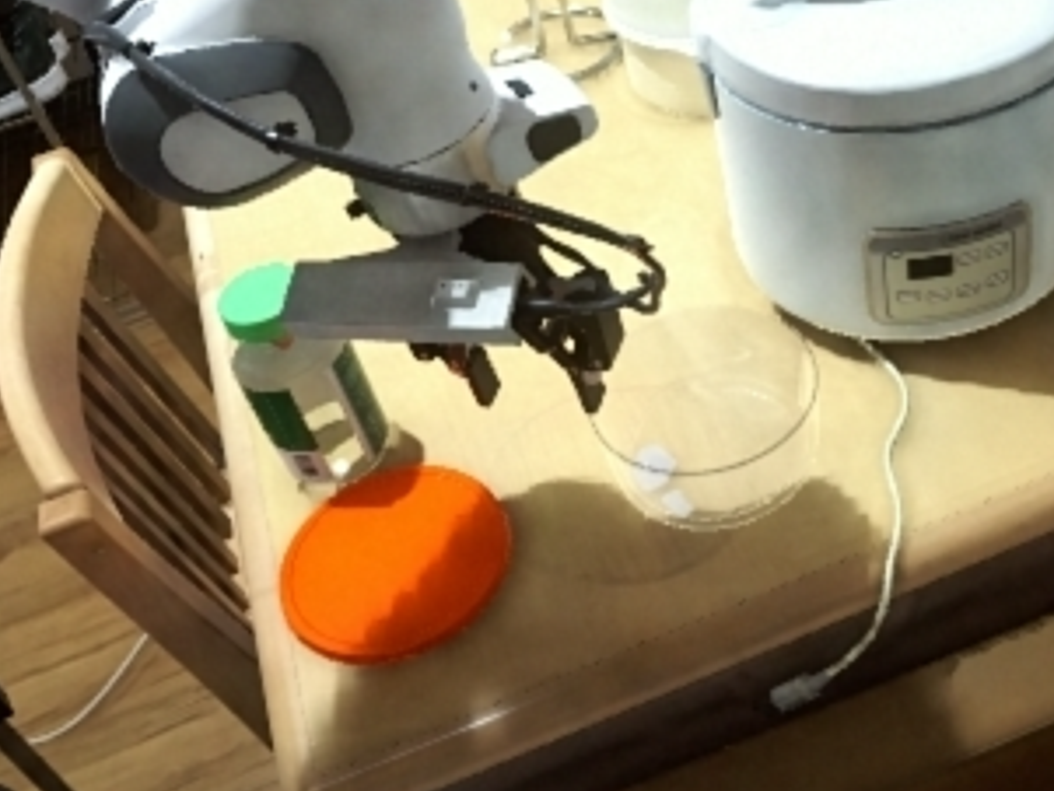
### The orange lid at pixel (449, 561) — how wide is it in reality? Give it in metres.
0.155

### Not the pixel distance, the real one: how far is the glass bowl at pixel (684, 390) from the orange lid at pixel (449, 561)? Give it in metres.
0.204

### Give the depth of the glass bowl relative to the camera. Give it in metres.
0.969

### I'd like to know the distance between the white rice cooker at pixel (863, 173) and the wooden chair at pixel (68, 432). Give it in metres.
0.581

